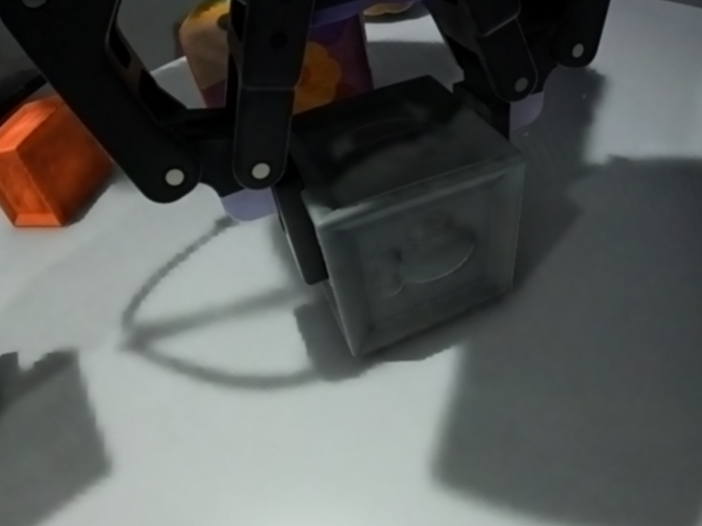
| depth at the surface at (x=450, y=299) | 14.5 centimeters |
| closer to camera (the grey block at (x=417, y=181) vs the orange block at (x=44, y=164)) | the grey block |
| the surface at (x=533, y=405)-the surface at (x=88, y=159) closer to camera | the surface at (x=533, y=405) |
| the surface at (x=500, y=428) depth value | 12.2 centimeters |
